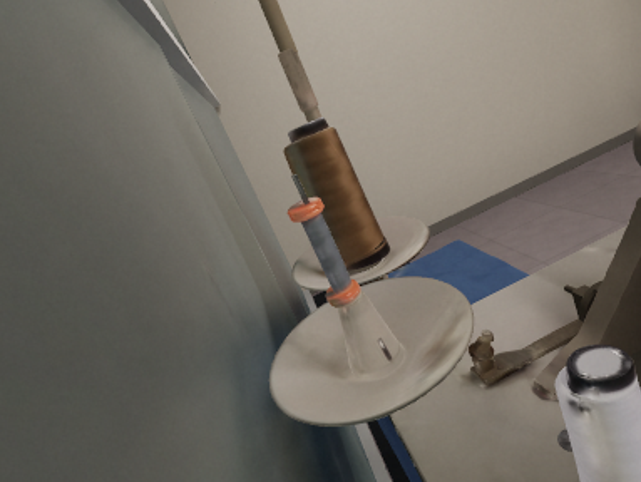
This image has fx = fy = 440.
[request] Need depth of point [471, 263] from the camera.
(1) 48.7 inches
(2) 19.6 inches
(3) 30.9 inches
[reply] (3)
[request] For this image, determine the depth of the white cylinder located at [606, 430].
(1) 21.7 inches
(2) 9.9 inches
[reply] (2)
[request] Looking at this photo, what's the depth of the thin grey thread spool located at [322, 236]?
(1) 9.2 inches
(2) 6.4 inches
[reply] (1)
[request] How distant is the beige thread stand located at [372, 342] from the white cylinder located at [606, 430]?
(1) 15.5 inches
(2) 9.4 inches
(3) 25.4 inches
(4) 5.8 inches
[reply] (4)
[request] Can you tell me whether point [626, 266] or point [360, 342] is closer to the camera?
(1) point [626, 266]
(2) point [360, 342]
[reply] (2)
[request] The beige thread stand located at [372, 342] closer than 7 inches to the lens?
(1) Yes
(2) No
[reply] (2)
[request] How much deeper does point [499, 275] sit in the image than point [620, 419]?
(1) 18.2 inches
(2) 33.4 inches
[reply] (1)
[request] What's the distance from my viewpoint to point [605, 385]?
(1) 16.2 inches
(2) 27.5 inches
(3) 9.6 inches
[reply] (3)
